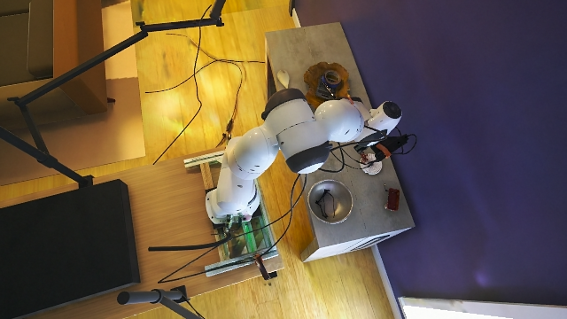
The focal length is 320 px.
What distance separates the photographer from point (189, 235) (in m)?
1.357

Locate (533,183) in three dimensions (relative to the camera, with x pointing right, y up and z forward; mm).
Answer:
(645, -63, 837)

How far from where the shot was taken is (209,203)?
1.347 meters

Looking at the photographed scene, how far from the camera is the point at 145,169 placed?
1454mm

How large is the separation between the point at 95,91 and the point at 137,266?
1.397m

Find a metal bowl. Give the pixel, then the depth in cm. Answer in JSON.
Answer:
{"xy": [342, 192], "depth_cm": 145.0}

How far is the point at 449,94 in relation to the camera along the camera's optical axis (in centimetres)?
107.9

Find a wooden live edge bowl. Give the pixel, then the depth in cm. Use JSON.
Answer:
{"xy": [315, 73], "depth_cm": 168.2}

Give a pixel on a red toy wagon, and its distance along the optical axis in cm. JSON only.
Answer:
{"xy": [390, 205], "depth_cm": 144.6}

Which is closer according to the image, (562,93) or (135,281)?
(562,93)

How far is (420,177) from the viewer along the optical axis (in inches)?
54.07

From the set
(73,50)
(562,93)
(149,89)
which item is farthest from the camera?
(149,89)

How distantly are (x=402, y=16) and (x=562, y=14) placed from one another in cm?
62.8

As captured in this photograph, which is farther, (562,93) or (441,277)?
(441,277)

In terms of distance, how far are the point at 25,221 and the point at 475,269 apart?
5.535 feet

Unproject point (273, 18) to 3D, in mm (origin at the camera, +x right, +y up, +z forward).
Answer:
(-89, 1237, 2841)

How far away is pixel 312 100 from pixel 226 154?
739 mm

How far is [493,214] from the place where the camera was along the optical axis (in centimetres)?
100.0

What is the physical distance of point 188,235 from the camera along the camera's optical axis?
1.357 metres

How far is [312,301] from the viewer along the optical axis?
78.84 inches
